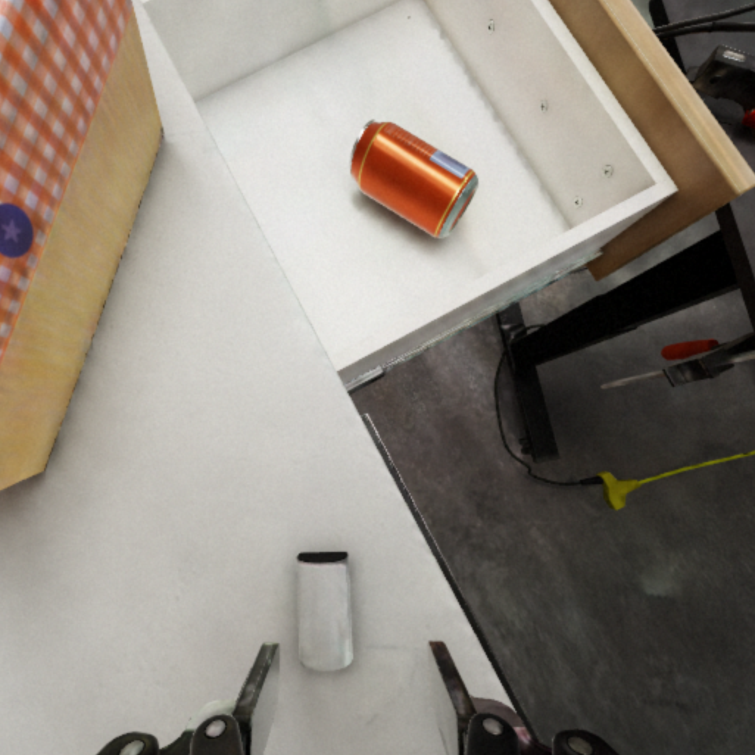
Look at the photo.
Prompt: Is the gripper lined up with the white flattened cylinder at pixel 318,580 to within 1 centimeter? Reply YES or NO.
Response: NO

Prompt: From fingertips to the orange-red soda can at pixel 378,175, what's the distance? Measure in cm.
Response: 37.4 centimeters

Prompt: In the image, to point at the spot at pixel 630,195, up or down for the end effector?
Response: up

